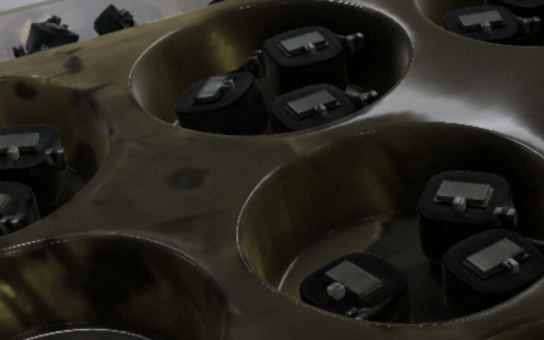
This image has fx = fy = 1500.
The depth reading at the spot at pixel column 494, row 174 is 19 inches.
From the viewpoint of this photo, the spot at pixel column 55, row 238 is 19 inches away.
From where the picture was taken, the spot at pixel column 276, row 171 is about 19 inches away.
